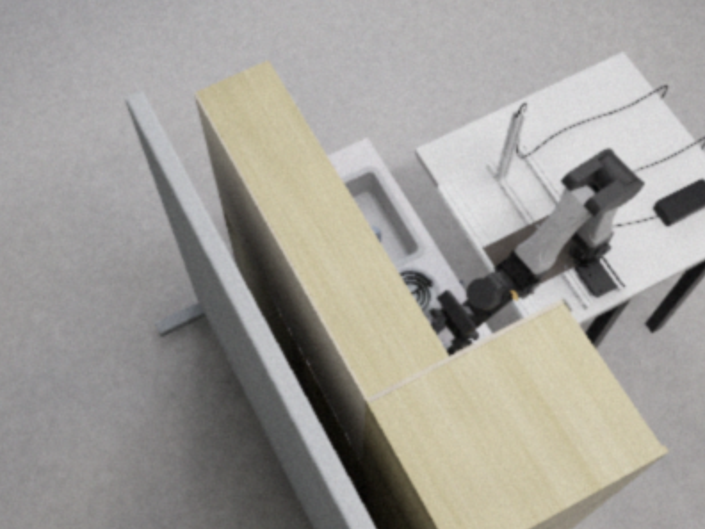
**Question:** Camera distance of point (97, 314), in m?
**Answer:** around 2.77 m

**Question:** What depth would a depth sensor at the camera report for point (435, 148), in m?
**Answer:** around 2.25 m

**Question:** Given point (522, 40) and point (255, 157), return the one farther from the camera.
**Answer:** point (522, 40)

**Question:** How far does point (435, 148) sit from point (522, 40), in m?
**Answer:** around 1.11 m

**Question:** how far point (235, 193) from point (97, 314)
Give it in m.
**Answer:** around 1.04 m

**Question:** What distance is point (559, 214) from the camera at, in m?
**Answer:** around 1.77 m

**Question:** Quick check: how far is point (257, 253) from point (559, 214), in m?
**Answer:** around 0.64 m

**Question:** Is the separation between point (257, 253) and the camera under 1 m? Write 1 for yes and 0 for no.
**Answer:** 0

